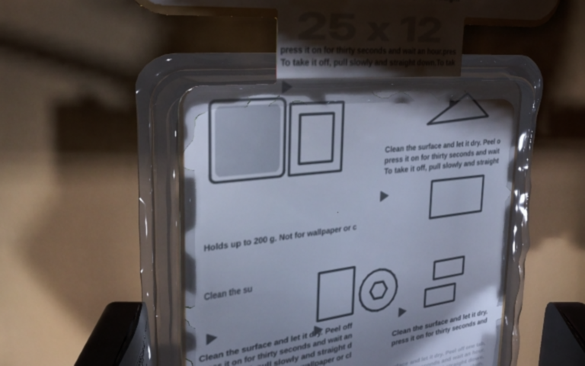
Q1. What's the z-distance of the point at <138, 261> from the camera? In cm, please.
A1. approx. 17.8 cm

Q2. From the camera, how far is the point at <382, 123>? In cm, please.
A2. approx. 13.5 cm

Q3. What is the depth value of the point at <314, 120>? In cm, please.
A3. approx. 12.7 cm

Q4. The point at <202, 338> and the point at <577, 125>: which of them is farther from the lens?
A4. the point at <577, 125>

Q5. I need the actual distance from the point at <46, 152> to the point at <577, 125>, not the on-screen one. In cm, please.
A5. approx. 13.4 cm

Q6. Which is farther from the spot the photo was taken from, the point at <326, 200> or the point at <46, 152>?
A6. the point at <46, 152>

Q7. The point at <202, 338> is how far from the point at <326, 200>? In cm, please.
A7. approx. 3.6 cm

